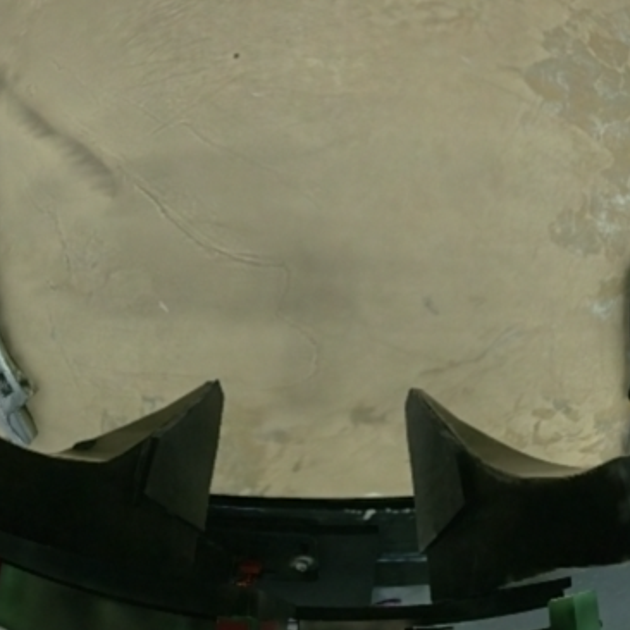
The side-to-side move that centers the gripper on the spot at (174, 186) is 3.0 inches left.
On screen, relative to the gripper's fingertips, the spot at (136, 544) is lower.
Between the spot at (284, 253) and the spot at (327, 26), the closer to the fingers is the spot at (284, 253).
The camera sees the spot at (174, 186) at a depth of 7.1 inches.
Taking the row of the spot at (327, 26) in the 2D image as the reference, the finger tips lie below it.
